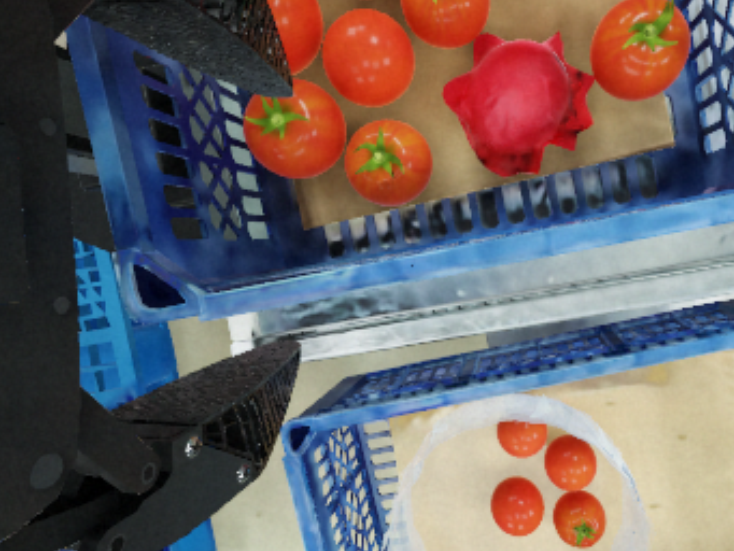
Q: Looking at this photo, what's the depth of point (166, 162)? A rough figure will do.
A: 93 cm
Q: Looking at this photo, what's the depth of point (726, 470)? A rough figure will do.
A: 51 cm
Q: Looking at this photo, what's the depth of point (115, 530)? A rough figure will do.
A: 11 cm
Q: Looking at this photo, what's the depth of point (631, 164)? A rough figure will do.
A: 33 cm
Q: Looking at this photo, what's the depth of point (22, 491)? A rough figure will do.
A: 8 cm
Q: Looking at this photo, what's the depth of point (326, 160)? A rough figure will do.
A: 34 cm
